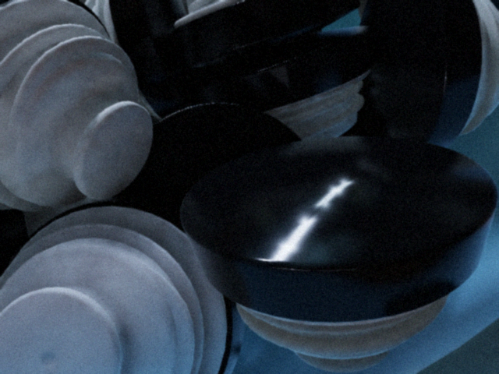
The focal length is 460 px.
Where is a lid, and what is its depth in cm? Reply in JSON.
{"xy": [322, 278], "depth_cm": 8.7}
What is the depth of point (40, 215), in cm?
19.6
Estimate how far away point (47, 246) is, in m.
0.126
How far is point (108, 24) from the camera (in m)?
0.196
